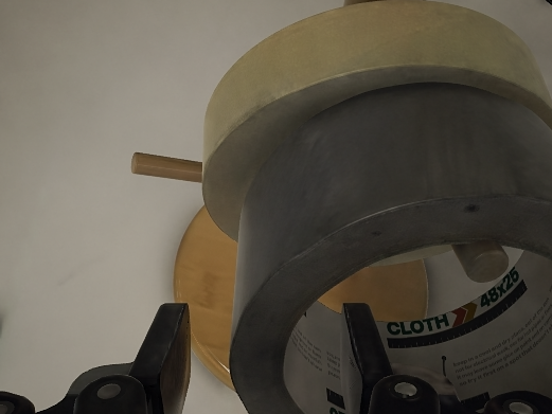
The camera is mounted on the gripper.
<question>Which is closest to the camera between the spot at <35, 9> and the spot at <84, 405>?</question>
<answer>I'd say the spot at <84, 405>.</answer>
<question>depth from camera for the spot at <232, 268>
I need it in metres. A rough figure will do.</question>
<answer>Maybe 0.37 meters.</answer>
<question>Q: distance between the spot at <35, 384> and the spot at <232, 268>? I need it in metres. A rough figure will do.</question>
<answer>It comes to 0.13 meters.</answer>
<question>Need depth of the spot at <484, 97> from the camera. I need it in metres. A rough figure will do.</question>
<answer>The camera is 0.14 meters from the spot at <484, 97>.</answer>
